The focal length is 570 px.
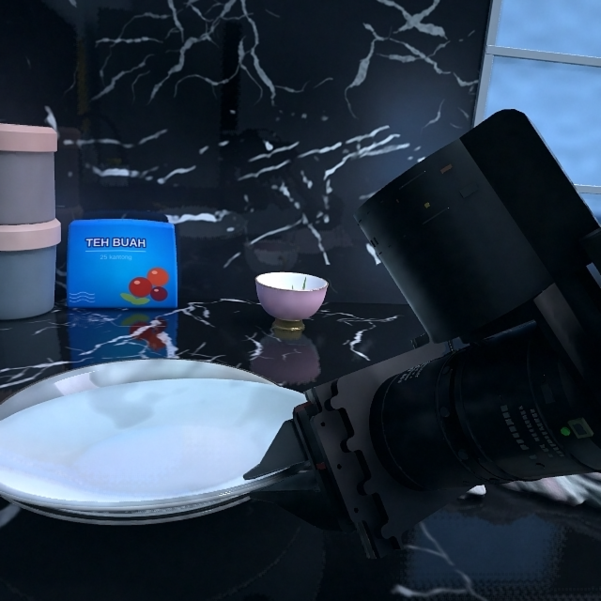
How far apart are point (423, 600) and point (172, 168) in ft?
2.083

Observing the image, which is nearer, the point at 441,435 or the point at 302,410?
the point at 441,435

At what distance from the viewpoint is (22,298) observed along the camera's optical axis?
0.688 m

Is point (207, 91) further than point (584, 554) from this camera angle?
Yes

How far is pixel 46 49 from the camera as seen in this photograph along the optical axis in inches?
28.31

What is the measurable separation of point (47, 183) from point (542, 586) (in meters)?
0.646

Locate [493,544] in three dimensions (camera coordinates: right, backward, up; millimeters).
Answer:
(123, -361, -155)

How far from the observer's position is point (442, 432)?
225 mm

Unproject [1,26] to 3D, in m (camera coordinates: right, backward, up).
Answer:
(-0.371, -0.704, 0.340)

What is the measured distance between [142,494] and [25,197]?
1.509 ft

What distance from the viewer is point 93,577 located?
12.21 inches

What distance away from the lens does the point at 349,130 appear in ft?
2.647

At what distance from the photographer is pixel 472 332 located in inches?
8.05

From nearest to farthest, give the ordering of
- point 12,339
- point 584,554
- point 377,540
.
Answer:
point 377,540, point 584,554, point 12,339

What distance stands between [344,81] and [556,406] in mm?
693

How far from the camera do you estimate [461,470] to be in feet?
0.743

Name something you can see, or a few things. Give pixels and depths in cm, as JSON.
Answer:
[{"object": "blue box", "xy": [116, 272], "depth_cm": 74.7}]

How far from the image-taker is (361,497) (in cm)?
25.5
